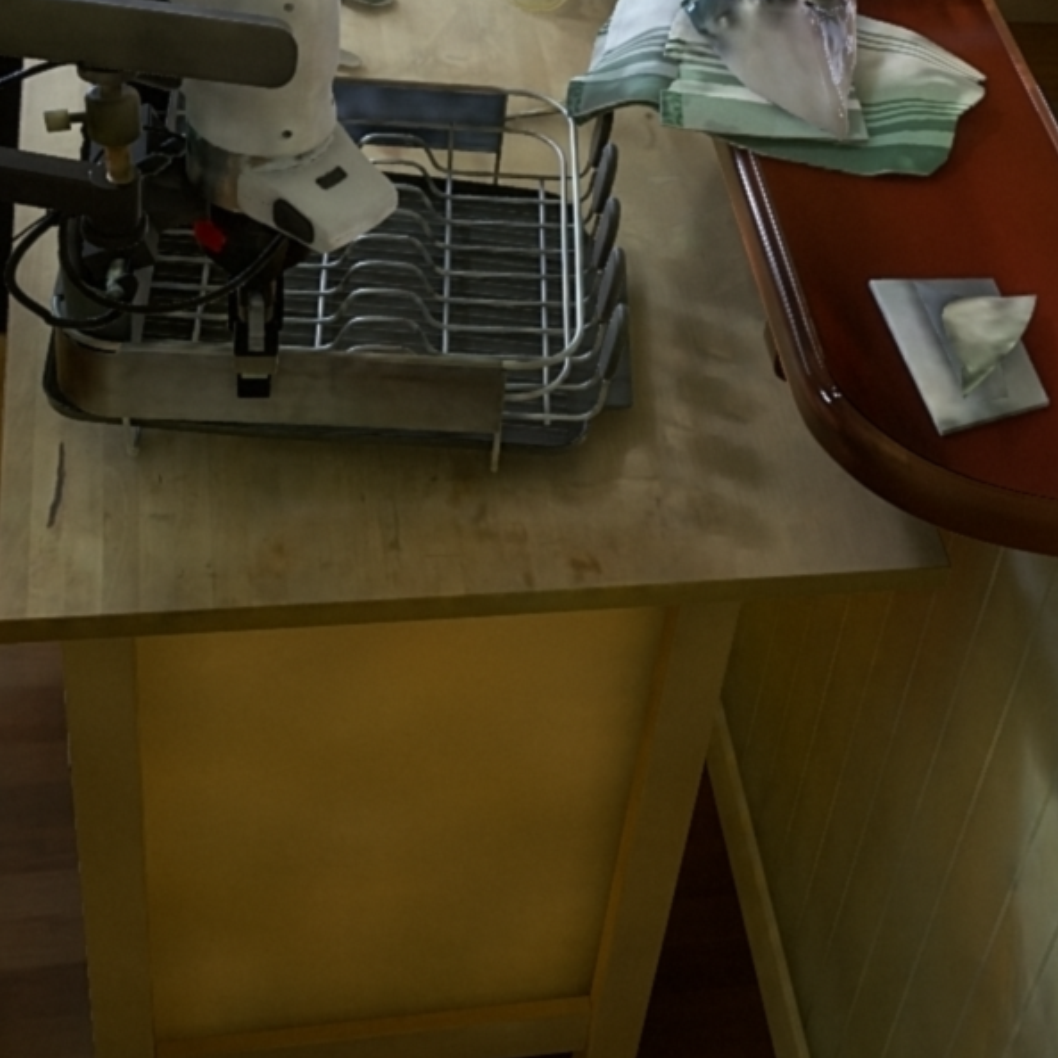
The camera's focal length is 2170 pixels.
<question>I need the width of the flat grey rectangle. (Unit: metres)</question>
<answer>0.09</answer>
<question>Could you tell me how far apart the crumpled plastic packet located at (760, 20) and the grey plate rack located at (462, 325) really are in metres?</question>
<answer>0.32</answer>
